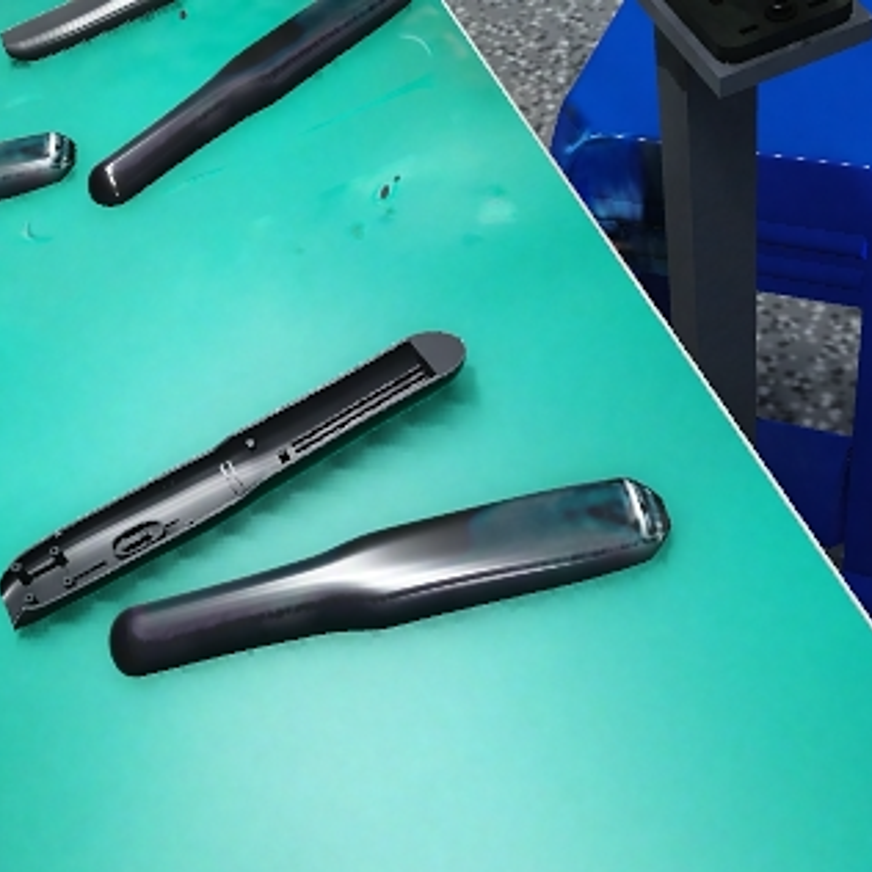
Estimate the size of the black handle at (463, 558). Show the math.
True size ≈ 23.1 cm
Endpoints: (107, 645), (666, 510)
Size in pixels = sqrt((666 - 107)^2 + (645 - 510)^2) = 575 px
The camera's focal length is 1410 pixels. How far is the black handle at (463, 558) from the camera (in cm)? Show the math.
Distance from the camera = focal length * true size / size in pixels = 1410 * 23.1 / 575 = 56.6 cm
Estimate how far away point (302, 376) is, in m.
0.669
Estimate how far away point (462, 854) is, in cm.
50.3
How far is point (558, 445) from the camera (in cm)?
60.3
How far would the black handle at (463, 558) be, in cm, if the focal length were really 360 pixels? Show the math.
Distance from the camera = focal length * true size / size in pixels = 360 * 23.1 / 575 = 14.5 cm
